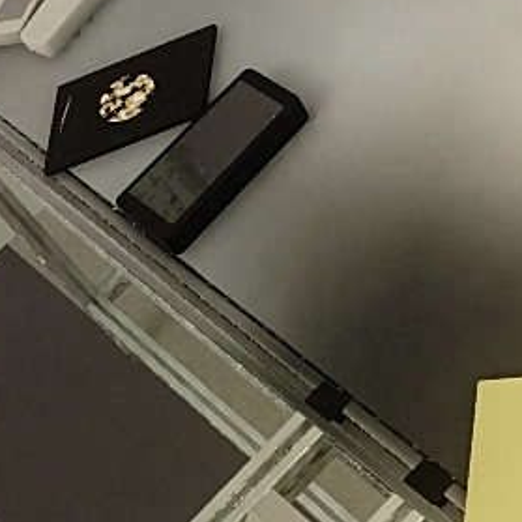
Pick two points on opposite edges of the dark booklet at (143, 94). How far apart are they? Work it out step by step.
True span ≈ 15.3 cm
Opposite edges: (50, 132), (211, 68)
Apparent span = √((211 - 50)² + (132 - 68)²) = 173 px
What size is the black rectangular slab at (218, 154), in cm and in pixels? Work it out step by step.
True span ≈ 15.9 cm
Opposite edges: (142, 231), (286, 88)
Apparent span = √((286 - 142)² + (231 - 88)²) = 203 px
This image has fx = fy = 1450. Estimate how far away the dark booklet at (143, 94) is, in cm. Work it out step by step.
Distance = focal length · true span / apparent span = 1450 · 15.3 / 173 = 128.2 cm
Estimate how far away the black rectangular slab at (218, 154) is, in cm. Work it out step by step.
Distance = focal length · true span / apparent span = 1450 · 15.9 / 203 = 113.6 cm
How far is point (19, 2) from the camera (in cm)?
134.9
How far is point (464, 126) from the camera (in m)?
1.06
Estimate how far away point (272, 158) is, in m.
1.12
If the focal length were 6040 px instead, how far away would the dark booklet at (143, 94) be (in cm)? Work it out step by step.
Distance = focal length · true span / apparent span = 6040 · 15.3 / 173 = 534.2 cm
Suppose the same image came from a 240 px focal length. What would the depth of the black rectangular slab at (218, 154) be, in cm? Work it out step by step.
Distance = focal length · true span / apparent span = 240 · 15.9 / 203 = 18.8 cm
